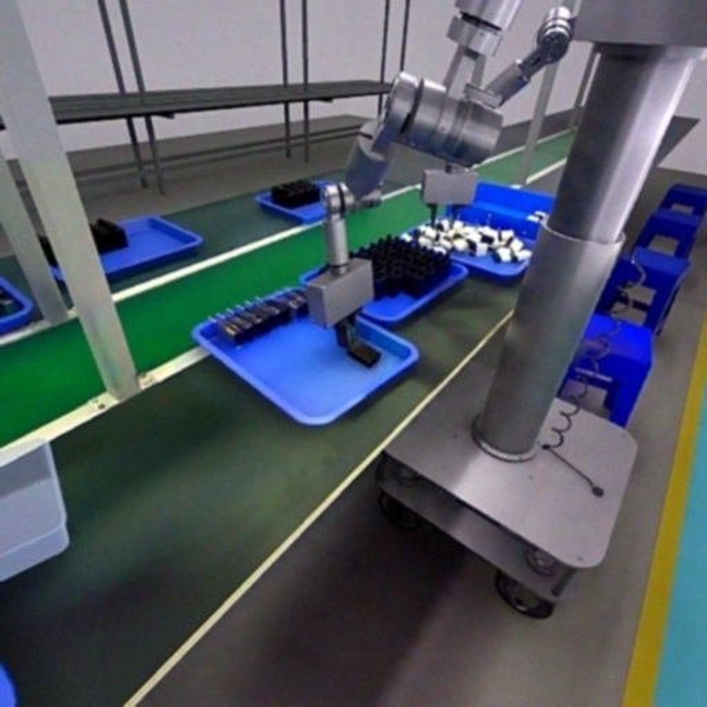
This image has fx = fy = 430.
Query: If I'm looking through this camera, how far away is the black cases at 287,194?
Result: roughly 158.3cm
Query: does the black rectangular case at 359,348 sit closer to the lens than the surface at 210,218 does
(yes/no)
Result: yes
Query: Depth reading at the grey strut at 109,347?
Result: roughly 70.3cm
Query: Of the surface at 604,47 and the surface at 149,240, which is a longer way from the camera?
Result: the surface at 149,240
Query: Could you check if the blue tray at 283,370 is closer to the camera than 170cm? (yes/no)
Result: yes
